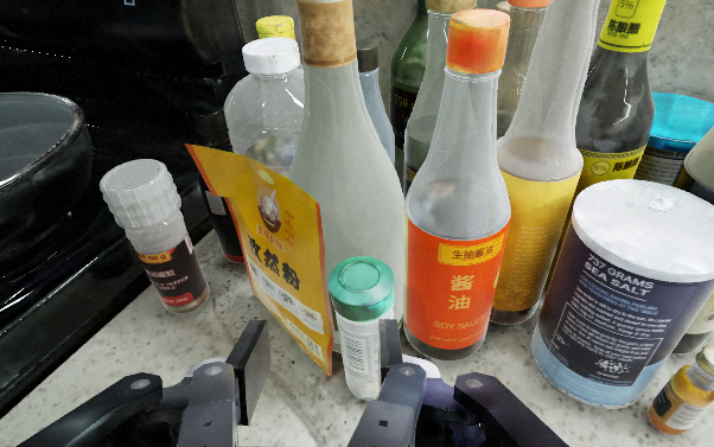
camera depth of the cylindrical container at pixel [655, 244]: 234 mm
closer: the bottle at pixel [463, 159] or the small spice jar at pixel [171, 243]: the bottle
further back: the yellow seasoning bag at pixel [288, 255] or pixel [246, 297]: pixel [246, 297]
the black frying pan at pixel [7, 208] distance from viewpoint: 342 mm
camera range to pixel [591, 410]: 304 mm
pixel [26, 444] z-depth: 99 mm
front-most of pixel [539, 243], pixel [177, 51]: pixel [539, 243]
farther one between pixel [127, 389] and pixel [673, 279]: pixel [673, 279]
